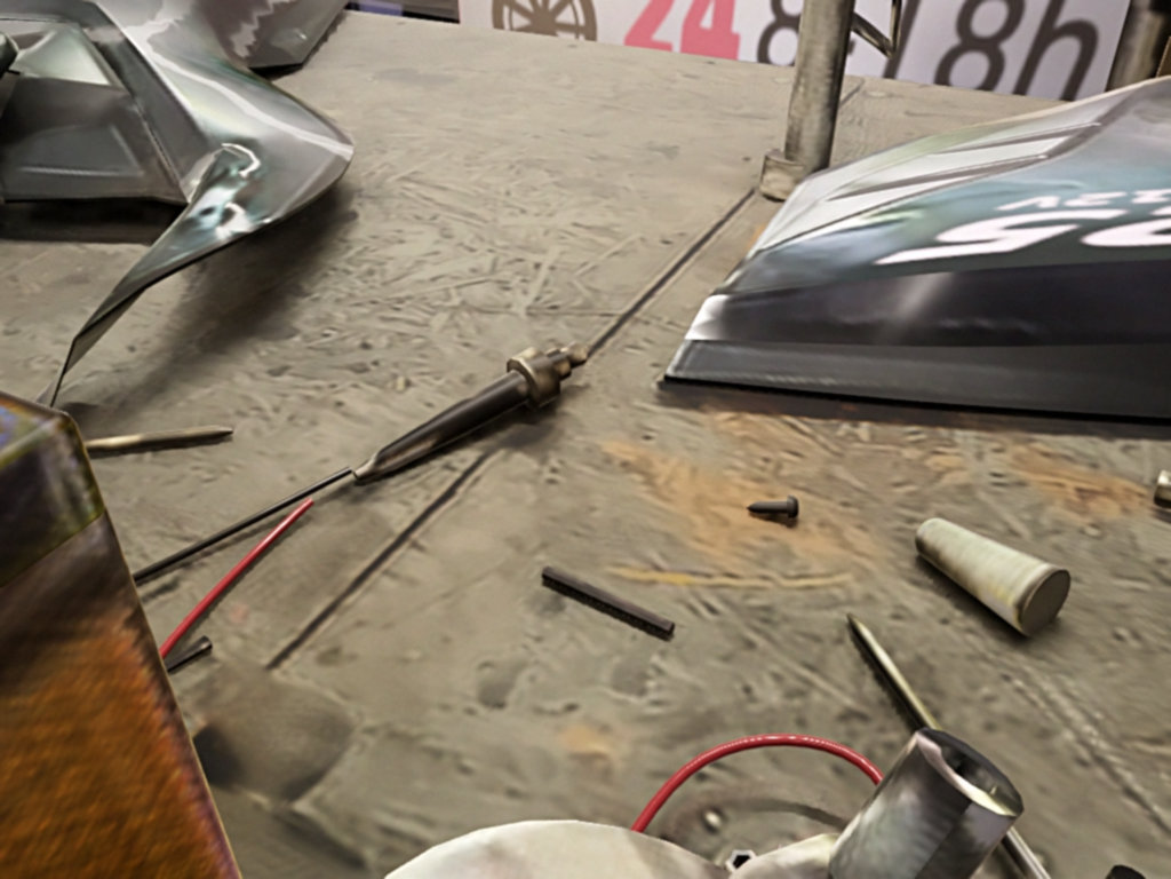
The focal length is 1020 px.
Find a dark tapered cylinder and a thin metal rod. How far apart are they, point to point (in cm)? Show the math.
Dark tapered cylinder: at (552, 366), depth ~ 34.9 cm
Thin metal rod: at (173, 436), depth ~ 34.1 cm
Difference in the image plane ~ 12.9 cm
Depth difference = 34.9 - 34.1 = 0.8 cm
Distance = sqrt(difference in the image plane**2 + depth difference**2) = sqrt(12.9**2 + 0.8**2) = 12.9 cm
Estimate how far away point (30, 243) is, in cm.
47.9
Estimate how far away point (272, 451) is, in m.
0.34
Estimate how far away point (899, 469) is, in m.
0.33
